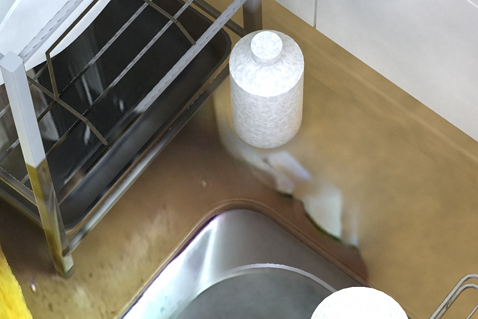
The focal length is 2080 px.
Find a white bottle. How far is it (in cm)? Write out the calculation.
Pixel: (255, 103)
Endpoints: (230, 88), (303, 88)
Size in the image = 303 - 230 = 73 px
Physical size ≈ 5.7 cm
Depth = focal length * physical size / size in the image = 2080 * 5.7 / 73 = 162.4 cm
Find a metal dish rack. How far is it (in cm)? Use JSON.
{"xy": [19, 84], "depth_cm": 134.4}
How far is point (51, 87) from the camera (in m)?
1.707
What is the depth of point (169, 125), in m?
1.688
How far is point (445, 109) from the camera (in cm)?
163.1
